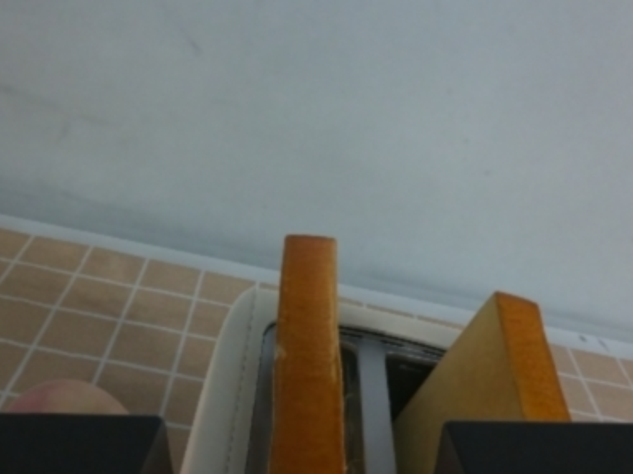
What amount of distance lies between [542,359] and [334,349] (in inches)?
2.92

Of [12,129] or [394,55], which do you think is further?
[12,129]

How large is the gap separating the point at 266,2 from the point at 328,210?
181 millimetres

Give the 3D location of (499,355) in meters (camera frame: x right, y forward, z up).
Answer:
(0.060, 0.201, -0.038)

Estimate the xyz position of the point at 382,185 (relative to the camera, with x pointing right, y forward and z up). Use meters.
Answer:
(0.055, 0.495, 0.043)

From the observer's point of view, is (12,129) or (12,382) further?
(12,129)

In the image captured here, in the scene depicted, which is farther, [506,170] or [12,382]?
[506,170]

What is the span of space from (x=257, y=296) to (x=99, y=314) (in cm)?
23.5

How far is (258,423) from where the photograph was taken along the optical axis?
0.213 m

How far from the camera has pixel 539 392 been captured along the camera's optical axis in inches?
7.43

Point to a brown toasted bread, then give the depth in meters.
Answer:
[309, 403], 0.157 meters

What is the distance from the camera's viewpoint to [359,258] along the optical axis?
538 millimetres

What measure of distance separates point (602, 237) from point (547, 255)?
47mm

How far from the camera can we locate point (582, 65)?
1.424 ft

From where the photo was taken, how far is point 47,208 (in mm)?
510

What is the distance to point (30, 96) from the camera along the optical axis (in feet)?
1.478

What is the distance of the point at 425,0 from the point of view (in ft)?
1.336

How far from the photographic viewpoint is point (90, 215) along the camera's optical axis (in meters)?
0.514
